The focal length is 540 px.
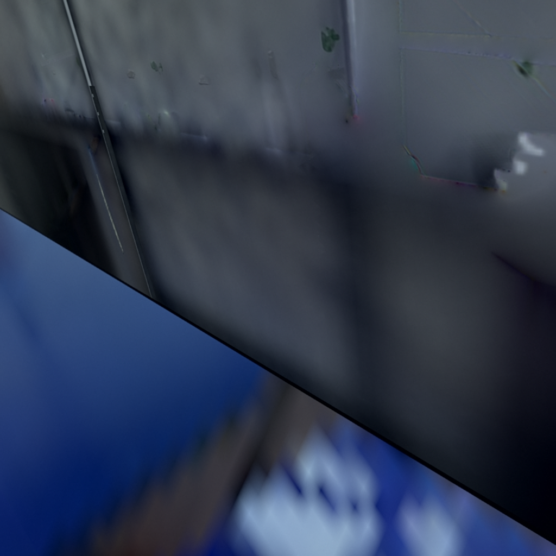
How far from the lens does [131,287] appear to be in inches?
93.49

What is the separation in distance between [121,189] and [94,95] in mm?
346

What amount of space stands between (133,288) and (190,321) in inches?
17.62

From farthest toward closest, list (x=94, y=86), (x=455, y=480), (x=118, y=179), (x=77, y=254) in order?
1. (x=77, y=254)
2. (x=118, y=179)
3. (x=94, y=86)
4. (x=455, y=480)

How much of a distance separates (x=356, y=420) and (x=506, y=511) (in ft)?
1.435

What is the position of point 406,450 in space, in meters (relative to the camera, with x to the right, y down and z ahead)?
(0.332, 0.447, 1.384)

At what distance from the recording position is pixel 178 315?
2117 mm

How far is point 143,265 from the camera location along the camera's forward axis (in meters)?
2.175

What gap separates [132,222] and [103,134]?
34.4 cm

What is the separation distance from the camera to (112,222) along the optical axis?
2.219 meters

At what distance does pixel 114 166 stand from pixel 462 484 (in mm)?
1546

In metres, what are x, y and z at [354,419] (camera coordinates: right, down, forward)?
(0.216, 0.399, 1.503)

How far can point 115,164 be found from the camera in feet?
6.417

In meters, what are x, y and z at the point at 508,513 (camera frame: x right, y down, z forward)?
(0.514, 0.526, 1.194)

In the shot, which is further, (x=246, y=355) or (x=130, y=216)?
(x=130, y=216)

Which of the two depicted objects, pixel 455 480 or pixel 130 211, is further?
pixel 130 211

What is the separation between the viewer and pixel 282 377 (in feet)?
5.595

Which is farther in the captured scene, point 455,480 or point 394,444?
point 394,444

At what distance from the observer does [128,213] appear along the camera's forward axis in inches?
81.09

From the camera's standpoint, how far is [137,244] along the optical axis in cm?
212.8

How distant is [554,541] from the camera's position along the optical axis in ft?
3.697

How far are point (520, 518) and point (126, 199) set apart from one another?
1.619 m

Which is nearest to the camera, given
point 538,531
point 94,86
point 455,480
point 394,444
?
point 538,531
